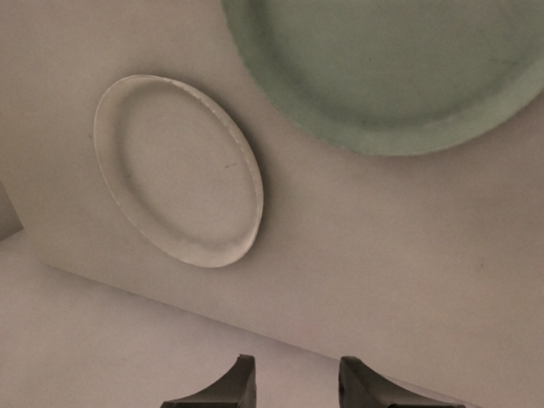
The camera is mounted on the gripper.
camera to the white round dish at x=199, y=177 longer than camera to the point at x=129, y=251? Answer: No.
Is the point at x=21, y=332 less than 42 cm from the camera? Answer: No.
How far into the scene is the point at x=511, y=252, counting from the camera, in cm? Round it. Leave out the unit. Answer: 29
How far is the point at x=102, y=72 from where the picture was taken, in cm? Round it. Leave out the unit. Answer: 40
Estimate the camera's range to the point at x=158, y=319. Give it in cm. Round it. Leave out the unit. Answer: 52
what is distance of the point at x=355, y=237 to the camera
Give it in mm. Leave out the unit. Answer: 348
